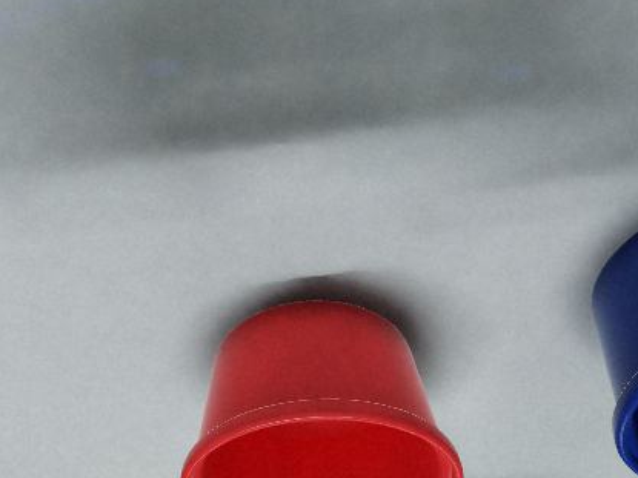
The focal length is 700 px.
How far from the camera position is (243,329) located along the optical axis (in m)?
0.188

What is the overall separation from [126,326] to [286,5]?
0.103m

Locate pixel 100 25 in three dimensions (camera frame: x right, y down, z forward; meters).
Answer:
(-0.042, -0.041, 0.131)

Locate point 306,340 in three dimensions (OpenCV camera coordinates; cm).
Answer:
(-0.3, 2.5, 17.6)

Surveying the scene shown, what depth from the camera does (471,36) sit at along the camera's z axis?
13.8 cm

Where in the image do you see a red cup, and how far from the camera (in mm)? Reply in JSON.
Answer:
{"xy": [343, 395], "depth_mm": 163}

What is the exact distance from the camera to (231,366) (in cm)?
18.1

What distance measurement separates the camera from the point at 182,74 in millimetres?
139

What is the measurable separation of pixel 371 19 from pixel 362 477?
0.442 feet

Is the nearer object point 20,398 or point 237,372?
point 237,372

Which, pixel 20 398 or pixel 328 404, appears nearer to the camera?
pixel 328 404

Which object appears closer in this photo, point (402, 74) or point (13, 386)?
point (402, 74)

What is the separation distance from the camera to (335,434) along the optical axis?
22.0 cm

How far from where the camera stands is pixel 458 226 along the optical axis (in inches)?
6.82

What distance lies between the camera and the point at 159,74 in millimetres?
139

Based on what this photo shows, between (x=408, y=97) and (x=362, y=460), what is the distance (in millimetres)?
116

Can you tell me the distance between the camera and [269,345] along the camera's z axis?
0.178 m

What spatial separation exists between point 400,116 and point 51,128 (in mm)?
75
